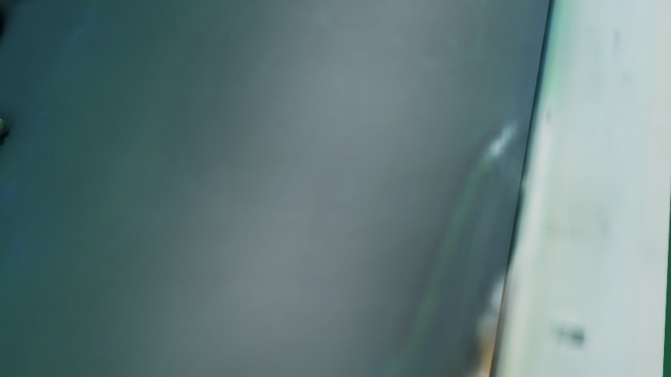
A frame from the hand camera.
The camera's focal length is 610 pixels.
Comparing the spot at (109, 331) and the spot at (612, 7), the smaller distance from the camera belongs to the spot at (109, 331).
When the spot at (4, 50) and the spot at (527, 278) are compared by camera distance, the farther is the spot at (4, 50).
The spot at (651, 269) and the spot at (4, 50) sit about 8.6 inches from each other.
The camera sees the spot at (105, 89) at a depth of 8.1 inches.
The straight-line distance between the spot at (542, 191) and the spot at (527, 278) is 1.1 inches.
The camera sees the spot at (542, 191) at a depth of 7.3 inches.
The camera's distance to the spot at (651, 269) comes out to 6.9 inches.
